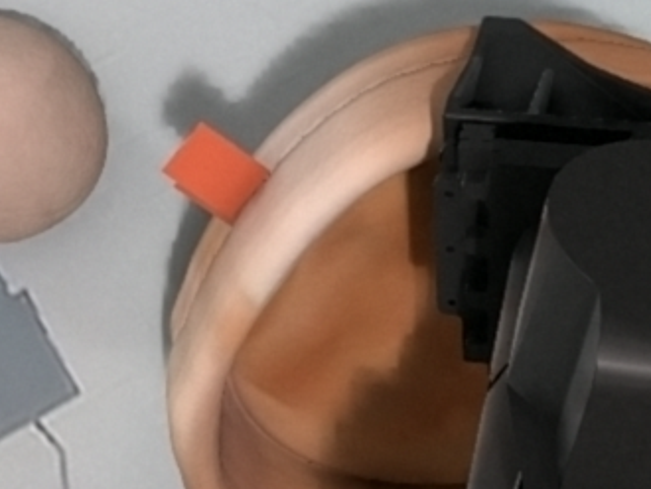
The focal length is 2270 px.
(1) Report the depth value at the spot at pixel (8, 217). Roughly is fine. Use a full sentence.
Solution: Relative to the camera, the spot at pixel (8, 217) sits at a depth of 85 centimeters.
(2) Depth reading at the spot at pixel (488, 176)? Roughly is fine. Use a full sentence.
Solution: The picture puts the spot at pixel (488, 176) at a depth of 60 centimeters.
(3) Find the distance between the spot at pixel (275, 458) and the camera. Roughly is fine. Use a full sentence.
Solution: In this image, the depth of the spot at pixel (275, 458) is roughly 80 centimeters.
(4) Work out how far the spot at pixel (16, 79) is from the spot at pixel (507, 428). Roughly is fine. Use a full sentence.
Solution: In the real scene, the spot at pixel (16, 79) and the spot at pixel (507, 428) are separated by 34 centimeters, point to point.
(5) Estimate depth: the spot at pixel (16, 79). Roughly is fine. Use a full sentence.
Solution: In this image, the depth of the spot at pixel (16, 79) is roughly 83 centimeters.
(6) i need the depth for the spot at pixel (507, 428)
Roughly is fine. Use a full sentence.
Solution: The spot at pixel (507, 428) sits 55 centimeters from the camera.
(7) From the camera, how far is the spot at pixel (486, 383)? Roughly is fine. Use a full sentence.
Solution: The spot at pixel (486, 383) sits 79 centimeters from the camera.
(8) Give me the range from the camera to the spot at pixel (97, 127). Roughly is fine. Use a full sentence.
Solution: The estimated depth of the spot at pixel (97, 127) from the camera is 86 centimeters.
